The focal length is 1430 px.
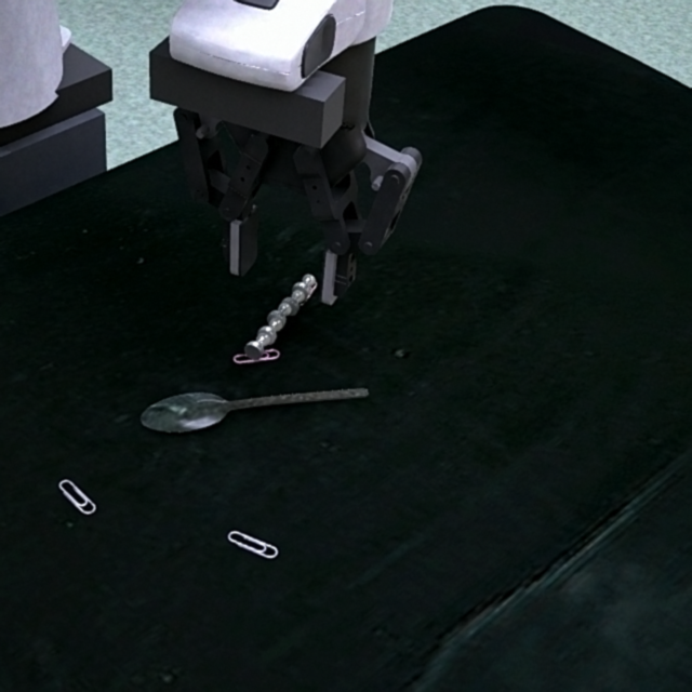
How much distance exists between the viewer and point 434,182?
3.250 ft

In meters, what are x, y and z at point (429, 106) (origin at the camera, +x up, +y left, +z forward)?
(0.178, -0.062, 1.067)

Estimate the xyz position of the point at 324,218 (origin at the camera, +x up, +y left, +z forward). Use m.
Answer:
(0.068, 0.011, 0.769)

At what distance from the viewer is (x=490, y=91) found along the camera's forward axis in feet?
3.58

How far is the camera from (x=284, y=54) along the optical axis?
63.7cm

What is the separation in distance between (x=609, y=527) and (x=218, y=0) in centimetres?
33.6

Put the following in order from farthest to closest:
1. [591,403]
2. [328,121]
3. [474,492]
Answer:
[591,403], [474,492], [328,121]

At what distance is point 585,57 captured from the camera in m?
1.14

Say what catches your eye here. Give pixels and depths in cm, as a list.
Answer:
- bulging rod (309,281): 87.7 cm
- spoon (177,411): 78.6 cm

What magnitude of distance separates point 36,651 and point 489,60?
0.64 metres

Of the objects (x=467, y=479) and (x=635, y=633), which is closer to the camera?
(x=635, y=633)

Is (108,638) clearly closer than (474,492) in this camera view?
Yes

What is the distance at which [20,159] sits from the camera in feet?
3.24

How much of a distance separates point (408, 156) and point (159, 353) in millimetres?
193

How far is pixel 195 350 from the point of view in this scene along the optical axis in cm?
83.6

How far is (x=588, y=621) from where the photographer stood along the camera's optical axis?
707 millimetres

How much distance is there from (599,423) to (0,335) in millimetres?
349

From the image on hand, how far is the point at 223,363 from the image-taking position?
0.83 metres
